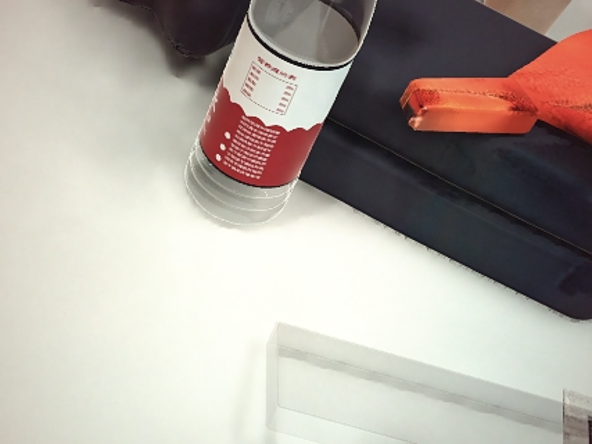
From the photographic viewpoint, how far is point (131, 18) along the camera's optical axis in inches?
35.18

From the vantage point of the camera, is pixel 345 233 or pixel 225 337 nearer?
pixel 225 337

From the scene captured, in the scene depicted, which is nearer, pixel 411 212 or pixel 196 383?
pixel 196 383

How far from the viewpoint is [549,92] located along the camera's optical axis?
810 millimetres

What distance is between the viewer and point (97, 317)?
0.70 meters

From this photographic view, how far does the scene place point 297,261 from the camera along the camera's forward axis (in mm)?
783

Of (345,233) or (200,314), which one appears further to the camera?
(345,233)

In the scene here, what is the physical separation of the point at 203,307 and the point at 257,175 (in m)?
0.08

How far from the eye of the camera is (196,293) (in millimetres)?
737

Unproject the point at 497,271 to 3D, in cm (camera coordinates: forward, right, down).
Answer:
(82.4, 12.3, 3.0)

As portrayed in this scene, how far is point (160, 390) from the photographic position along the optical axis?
0.68m

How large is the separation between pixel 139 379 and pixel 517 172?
0.26 meters

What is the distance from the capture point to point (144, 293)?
2.375ft

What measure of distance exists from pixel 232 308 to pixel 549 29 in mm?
461

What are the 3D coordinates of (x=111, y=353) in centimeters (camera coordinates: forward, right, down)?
(68.7, -9.4, 6.7)

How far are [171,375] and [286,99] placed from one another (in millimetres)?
157

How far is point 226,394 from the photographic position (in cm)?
69.4

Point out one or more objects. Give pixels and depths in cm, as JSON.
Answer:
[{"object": "water bottle", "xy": [283, 82], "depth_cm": 70.9}]
